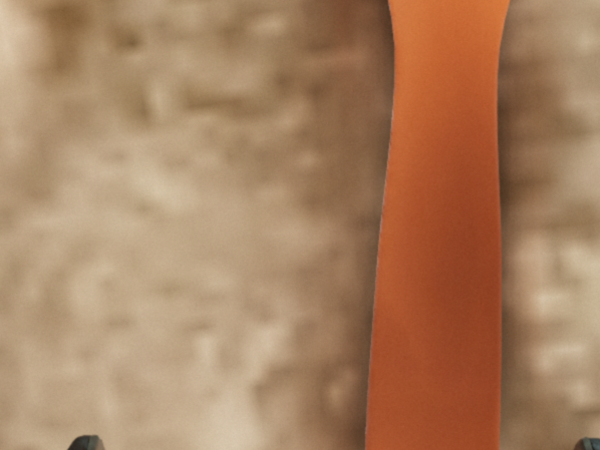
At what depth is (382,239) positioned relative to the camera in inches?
5.76

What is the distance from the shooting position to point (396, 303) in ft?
0.48

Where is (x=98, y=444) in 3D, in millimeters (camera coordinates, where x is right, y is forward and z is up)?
(-27, 117, -29)

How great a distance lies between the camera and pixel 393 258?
14.7 cm

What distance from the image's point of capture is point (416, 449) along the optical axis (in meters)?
0.15

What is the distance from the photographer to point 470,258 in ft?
0.48

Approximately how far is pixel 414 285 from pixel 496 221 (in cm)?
1.7

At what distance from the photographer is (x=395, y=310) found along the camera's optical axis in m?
0.15

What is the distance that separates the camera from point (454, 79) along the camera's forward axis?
145mm

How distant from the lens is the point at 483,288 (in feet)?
0.48

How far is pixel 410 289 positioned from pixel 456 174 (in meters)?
0.02

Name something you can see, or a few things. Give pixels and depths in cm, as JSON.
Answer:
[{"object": "orange spoon", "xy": [447, 312], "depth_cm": 14.8}]

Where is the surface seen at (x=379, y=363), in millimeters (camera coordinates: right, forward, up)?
(13, 148, -23)

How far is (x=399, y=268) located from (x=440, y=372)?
0.02m
